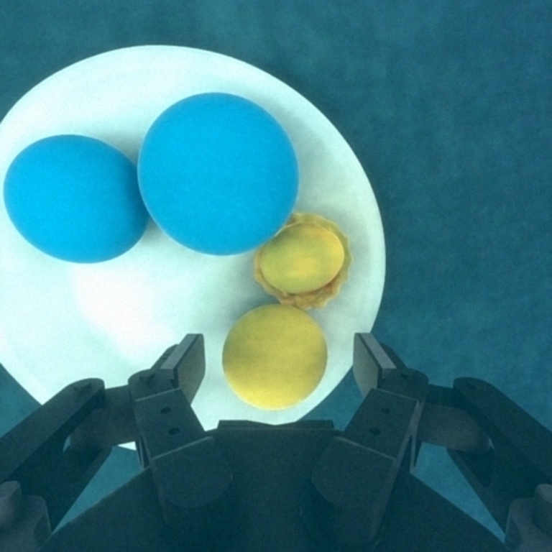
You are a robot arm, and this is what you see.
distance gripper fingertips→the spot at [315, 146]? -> 0.097 m.
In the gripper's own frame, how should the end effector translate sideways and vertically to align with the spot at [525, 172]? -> 0.136 m to the right, 0.086 m up.
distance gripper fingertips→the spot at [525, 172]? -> 0.167 m.
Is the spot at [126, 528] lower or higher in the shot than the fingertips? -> Lower.
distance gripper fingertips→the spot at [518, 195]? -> 0.160 m.
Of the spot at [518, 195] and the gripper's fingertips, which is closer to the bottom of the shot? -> The gripper's fingertips.
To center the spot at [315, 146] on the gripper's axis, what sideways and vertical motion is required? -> 0.017 m to the right, 0.095 m up.
